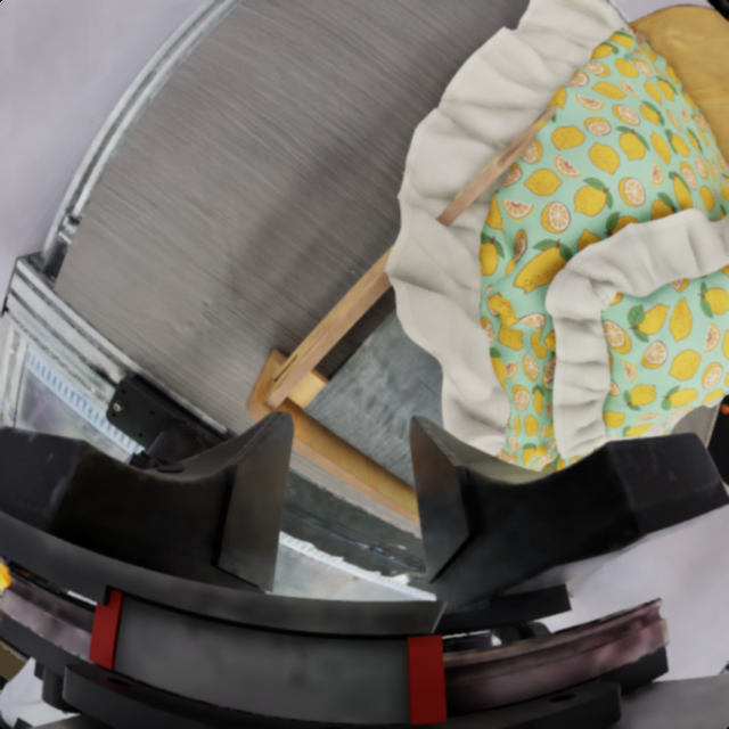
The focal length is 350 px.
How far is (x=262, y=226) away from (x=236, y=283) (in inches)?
2.31

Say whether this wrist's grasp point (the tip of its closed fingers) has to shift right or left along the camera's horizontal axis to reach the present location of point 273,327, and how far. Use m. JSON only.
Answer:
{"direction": "left", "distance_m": 0.082}

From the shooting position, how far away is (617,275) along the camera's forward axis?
16.6cm

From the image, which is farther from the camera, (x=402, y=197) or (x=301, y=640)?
(x=402, y=197)

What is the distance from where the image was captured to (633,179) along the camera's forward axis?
16.0cm

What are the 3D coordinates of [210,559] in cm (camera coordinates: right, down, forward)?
(-3.3, 4.1, 6.2)

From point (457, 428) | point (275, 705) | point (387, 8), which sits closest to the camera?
point (275, 705)

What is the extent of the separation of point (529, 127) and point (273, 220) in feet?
0.736

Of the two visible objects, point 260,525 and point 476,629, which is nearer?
point 476,629

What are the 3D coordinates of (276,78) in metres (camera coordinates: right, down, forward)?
(-0.079, -0.257, 0.238)

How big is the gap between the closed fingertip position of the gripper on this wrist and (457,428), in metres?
0.074

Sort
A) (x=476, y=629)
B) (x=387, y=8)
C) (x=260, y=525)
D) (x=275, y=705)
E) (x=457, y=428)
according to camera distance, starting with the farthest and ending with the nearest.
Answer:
(x=387, y=8), (x=457, y=428), (x=260, y=525), (x=476, y=629), (x=275, y=705)

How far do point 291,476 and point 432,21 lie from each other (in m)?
0.518

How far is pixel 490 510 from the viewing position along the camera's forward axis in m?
0.066

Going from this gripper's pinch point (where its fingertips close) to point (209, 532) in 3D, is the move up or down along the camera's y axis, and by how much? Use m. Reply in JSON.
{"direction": "down", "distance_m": 0.017}

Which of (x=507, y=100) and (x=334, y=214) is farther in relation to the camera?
(x=334, y=214)

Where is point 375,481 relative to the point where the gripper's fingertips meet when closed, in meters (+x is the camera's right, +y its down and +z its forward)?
(0.014, 0.080, 0.147)

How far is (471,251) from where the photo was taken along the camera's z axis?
213 mm

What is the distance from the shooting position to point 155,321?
317mm

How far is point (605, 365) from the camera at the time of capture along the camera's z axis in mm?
198

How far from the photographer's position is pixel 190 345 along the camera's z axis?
330 mm

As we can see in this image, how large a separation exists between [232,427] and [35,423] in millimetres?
326

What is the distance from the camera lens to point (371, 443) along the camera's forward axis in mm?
292

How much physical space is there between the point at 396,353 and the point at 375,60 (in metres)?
0.269

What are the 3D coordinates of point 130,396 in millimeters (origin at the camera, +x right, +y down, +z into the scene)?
(-252, 35, 323)

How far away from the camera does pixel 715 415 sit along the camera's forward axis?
1.471 ft

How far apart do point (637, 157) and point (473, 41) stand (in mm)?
206
